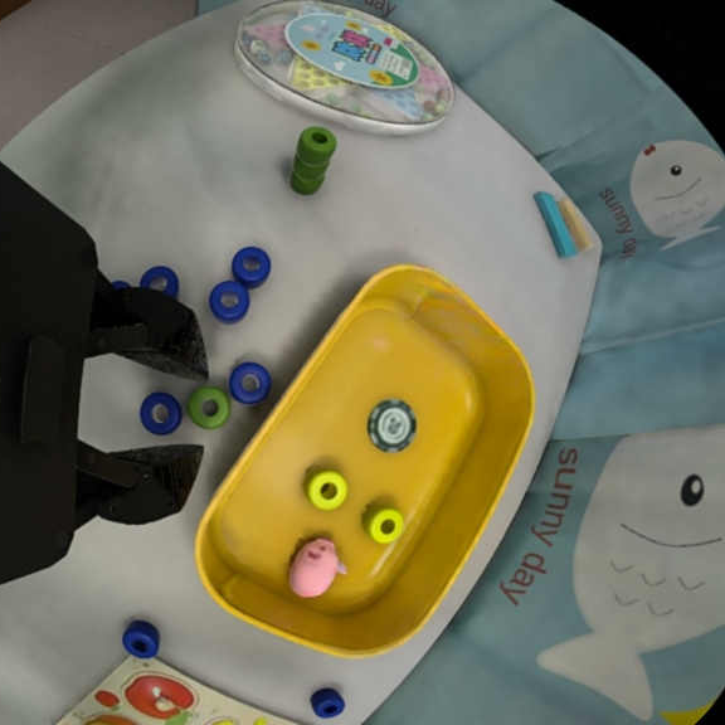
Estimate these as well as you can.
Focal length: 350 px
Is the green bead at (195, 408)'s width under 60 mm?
Yes.
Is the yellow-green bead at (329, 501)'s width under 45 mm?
Yes.
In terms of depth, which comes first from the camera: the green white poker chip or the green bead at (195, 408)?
The green bead.
